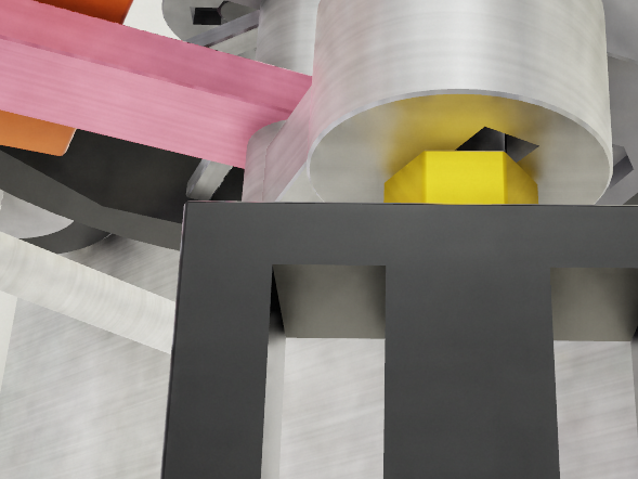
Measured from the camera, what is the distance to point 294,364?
10.49 inches

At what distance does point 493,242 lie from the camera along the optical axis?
106 millimetres

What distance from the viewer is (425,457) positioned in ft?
0.324

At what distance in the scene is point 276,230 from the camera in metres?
0.107

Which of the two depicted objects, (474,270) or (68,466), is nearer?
(474,270)

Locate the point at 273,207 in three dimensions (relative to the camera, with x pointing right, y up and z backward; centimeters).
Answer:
(-0.4, 0.3, -10.8)

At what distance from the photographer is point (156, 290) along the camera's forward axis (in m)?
0.315

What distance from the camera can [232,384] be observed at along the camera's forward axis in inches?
4.02

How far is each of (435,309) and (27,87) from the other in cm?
6.8

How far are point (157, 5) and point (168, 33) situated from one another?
1.6 centimetres

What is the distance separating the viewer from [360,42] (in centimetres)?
11.2

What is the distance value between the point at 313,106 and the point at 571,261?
0.027m

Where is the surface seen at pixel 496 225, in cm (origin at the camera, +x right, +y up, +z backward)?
(1.4, 0.1, -10.7)

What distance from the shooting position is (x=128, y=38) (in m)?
0.150

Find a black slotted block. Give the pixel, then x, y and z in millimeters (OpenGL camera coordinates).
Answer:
(506, 263), at (15, -2, -105)

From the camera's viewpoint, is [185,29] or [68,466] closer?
[185,29]

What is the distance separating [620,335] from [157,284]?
20.8 cm

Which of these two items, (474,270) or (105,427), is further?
(105,427)
